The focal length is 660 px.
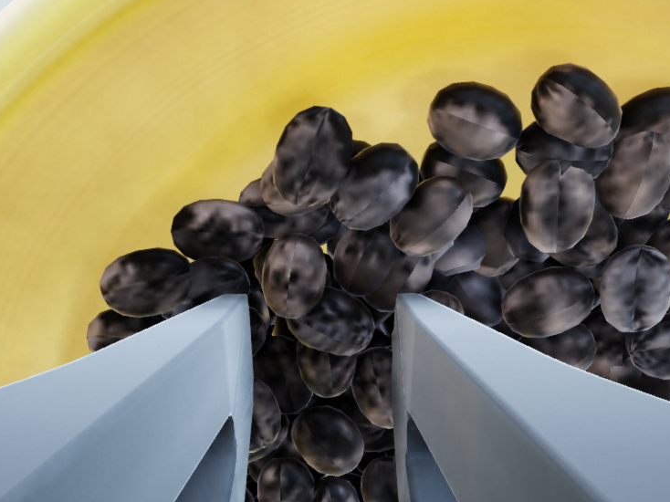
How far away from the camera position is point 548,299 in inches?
3.08

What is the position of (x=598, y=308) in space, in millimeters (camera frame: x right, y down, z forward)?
(37, 8, 91)

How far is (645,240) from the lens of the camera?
0.260ft

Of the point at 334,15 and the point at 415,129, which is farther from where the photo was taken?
the point at 415,129

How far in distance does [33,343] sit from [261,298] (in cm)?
2.8

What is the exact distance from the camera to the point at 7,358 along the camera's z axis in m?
0.075

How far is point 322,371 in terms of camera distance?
8.1cm

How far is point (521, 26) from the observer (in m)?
0.068

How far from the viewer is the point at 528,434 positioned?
0.030 meters

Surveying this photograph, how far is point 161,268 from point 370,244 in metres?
0.025

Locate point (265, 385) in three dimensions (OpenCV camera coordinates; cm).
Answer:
(-0.9, 1.7, 8.3)

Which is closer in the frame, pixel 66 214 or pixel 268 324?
pixel 66 214

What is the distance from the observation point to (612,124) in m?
0.069

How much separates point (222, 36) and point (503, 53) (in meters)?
0.032

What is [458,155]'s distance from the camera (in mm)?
75

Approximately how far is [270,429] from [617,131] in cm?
5.4

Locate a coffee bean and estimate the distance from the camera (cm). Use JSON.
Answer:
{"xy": [354, 330], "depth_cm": 7.9}
